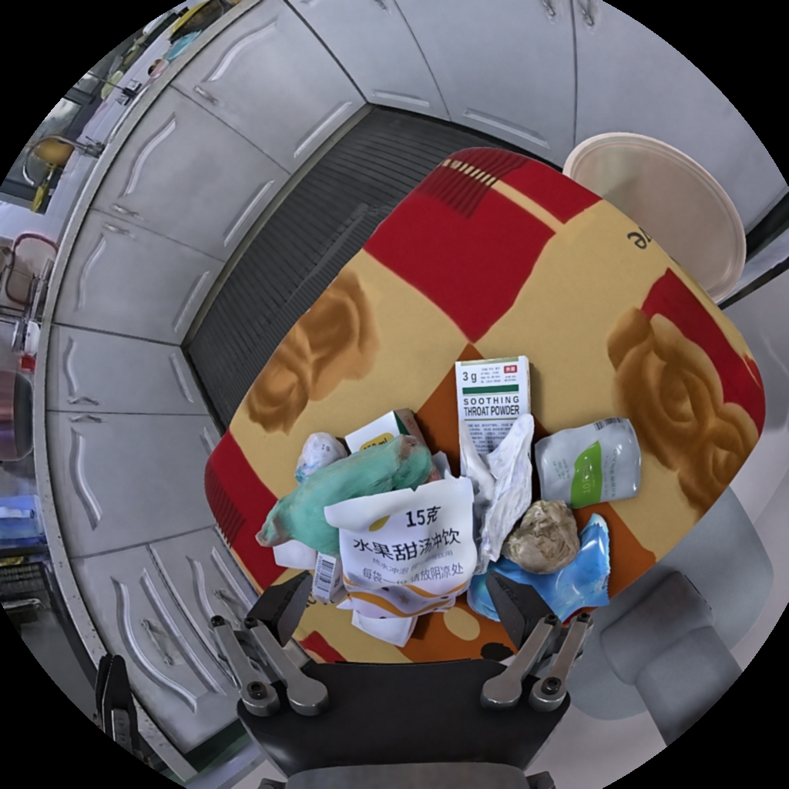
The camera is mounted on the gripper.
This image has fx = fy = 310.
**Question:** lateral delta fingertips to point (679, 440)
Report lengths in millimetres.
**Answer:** It comes to 228 millimetres right.

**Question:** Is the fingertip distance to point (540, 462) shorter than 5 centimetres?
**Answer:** no

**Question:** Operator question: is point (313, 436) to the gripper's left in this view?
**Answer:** yes

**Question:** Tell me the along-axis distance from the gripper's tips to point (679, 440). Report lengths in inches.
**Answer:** About 0.2 inches, forward only.

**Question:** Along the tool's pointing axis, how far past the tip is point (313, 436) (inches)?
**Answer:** Approx. 4.5 inches.

